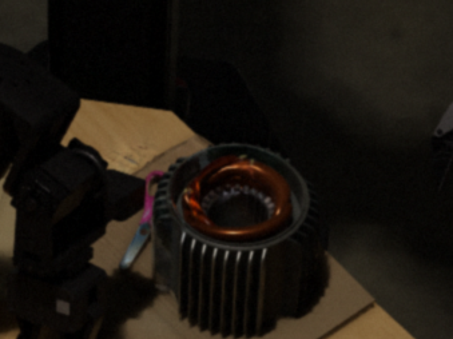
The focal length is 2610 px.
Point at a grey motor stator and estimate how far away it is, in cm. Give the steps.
Position in the image: (210, 226)
Edge pixels: (235, 143), (235, 329)
Apparent size = 329 - 143 = 186 px
Physical size ≈ 18.7 cm
Distance from the camera = focal length * physical size / apparent size = 2610 * 18.7 / 186 = 262.4 cm
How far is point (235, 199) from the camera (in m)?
2.625
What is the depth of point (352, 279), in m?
2.665
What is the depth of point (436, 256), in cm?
367.5
